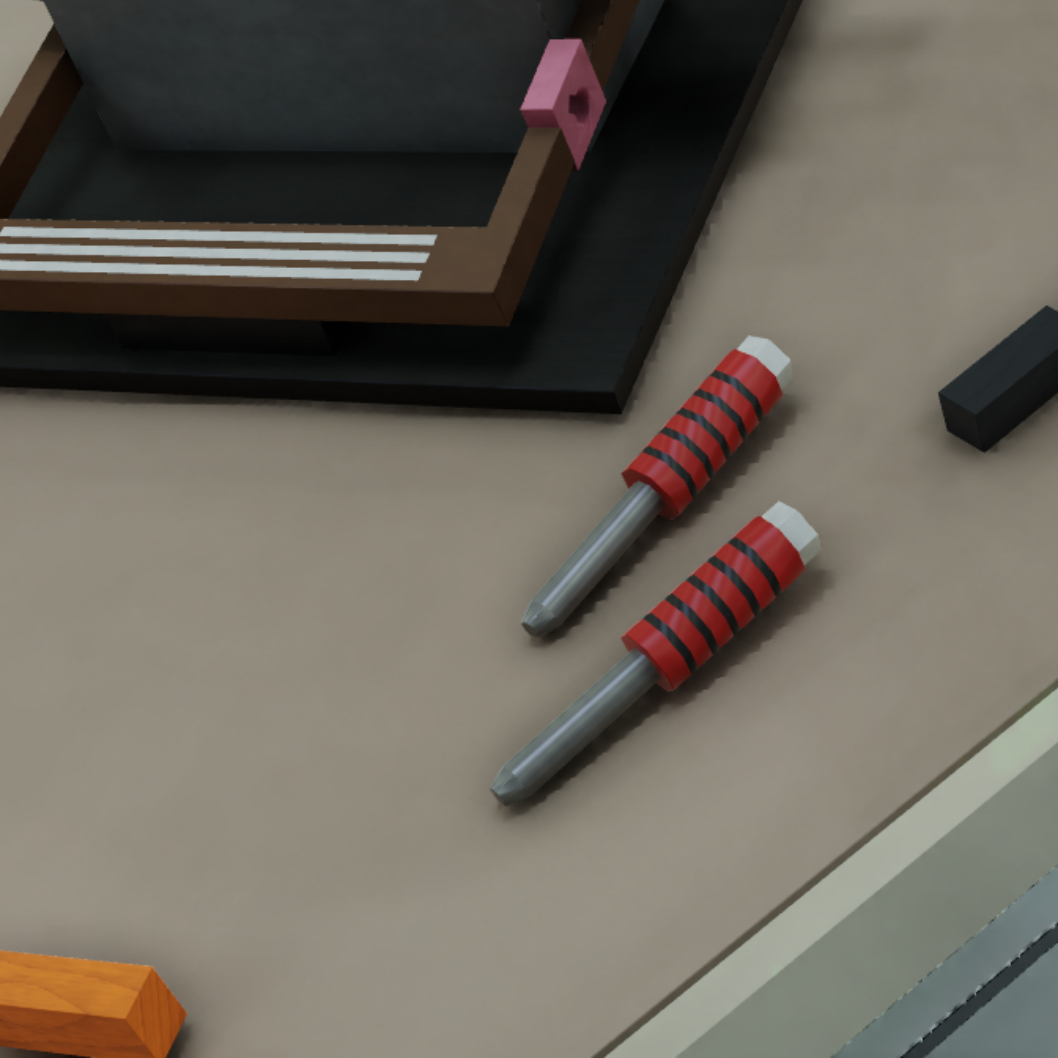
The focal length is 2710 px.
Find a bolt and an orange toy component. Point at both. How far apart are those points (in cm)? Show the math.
Bolt: pixel (762, 543), depth ~ 55.7 cm
Orange toy component: pixel (55, 1019), depth ~ 51.5 cm
Gap across the image ~ 16.1 cm
Depth gap = 55.7 - 51.5 = 4.2 cm
Straight-line distance = sqrt(gap across the image**2 + depth gap**2) = sqrt(16.1**2 + 4.2**2) = 16.6 cm
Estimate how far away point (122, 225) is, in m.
0.66
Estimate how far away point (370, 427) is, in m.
0.64
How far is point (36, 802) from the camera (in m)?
0.58
